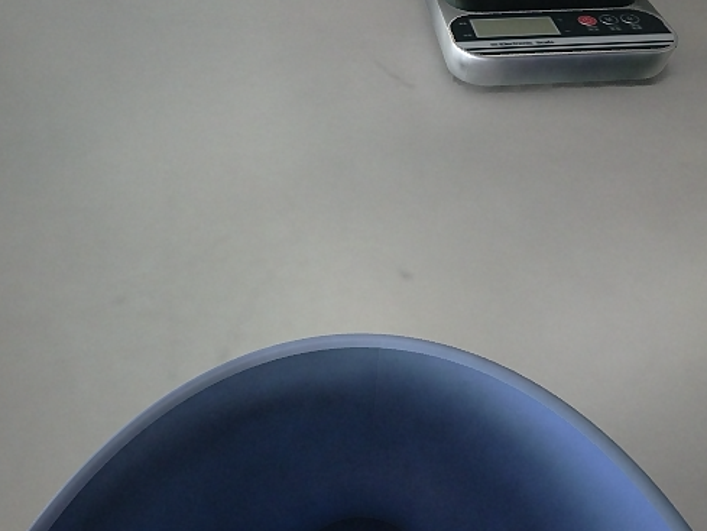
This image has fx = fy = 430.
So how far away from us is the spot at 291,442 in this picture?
approx. 8.1 centimetres
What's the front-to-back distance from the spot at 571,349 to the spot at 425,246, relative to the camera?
approx. 3.3 centimetres
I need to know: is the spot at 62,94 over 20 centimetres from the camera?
yep
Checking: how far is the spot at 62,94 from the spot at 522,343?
approx. 31.3 centimetres
